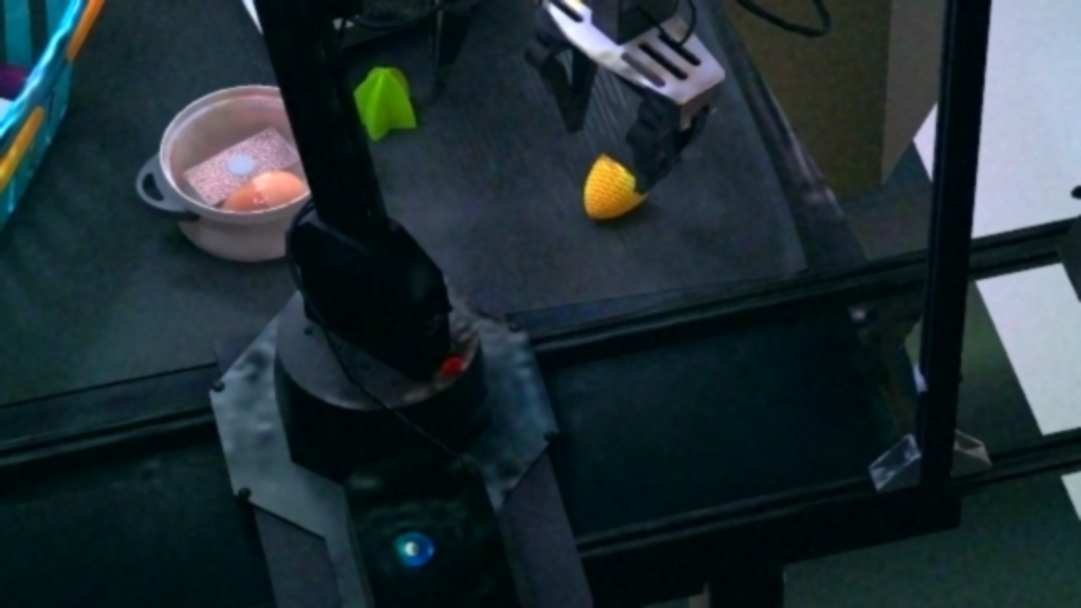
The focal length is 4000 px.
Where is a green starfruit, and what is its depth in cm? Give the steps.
Location: (391, 83)
Edge pixels: (374, 69), (391, 128)
Size in the image = √((391 − 374)² + (128 − 69)²) = 61 px
True size ≈ 4.2 cm
Depth = focal length × true size ÷ size in the image = 4000 × 4.2 ÷ 61 = 275.4 cm
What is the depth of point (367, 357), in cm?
241.6
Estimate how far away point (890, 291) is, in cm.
256.6
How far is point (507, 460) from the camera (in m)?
2.46
